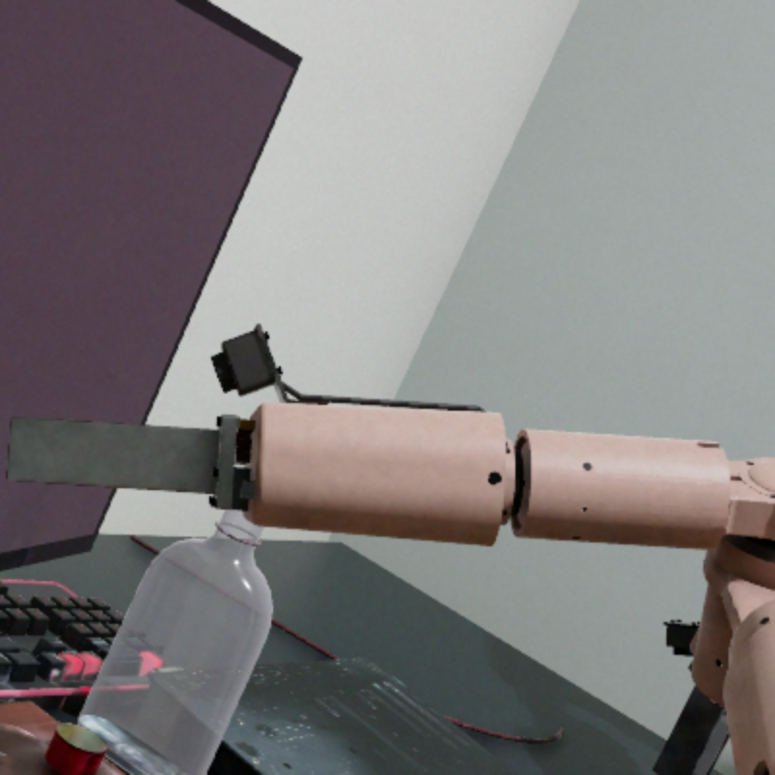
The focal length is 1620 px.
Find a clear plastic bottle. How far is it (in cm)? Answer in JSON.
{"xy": [208, 650], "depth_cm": 92.4}
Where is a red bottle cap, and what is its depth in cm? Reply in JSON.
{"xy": [82, 750], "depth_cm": 87.0}
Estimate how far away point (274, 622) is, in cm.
135.5
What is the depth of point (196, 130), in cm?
84.8
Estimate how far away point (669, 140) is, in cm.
165.7
